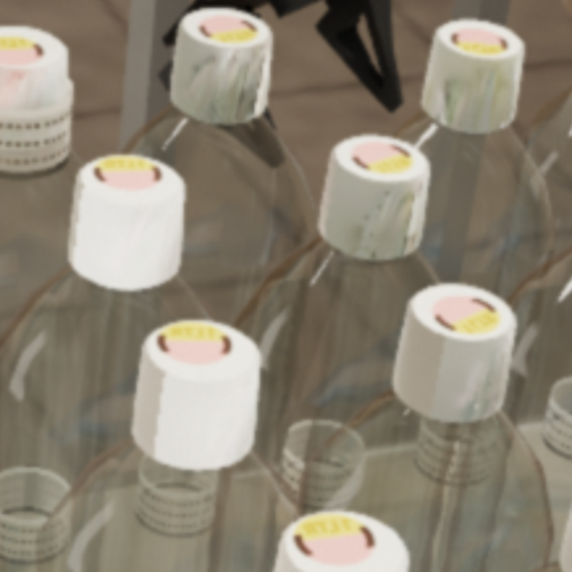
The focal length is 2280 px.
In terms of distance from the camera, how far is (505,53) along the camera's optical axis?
691 millimetres

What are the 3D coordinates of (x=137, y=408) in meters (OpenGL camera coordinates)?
(-0.035, -0.029, -0.540)

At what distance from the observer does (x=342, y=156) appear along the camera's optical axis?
635 millimetres

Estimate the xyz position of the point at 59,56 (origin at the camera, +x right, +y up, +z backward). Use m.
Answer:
(-0.063, 0.064, -0.642)

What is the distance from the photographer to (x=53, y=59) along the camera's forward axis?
0.64 meters

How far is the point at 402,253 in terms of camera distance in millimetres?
639

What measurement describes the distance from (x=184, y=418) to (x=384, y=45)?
0.83 meters

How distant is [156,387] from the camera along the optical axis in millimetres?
530

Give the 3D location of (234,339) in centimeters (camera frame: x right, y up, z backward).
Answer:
(-1.2, -1.3, -54.2)

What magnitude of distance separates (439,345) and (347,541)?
9.2 centimetres

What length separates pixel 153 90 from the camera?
2.22m

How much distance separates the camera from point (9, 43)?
0.65 m

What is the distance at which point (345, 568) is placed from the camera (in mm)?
480

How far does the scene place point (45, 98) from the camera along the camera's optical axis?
0.64 meters
